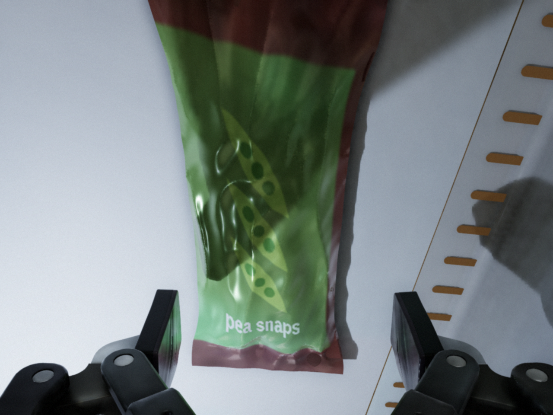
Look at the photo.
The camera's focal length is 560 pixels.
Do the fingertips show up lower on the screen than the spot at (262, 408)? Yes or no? no
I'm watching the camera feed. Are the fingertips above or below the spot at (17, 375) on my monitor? above
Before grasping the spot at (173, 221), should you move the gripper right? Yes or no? no
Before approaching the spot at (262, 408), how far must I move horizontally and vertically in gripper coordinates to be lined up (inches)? left 0.4 inches, down 3.3 inches
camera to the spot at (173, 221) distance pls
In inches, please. 8.0 inches
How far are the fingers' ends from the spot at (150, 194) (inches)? 2.4 inches
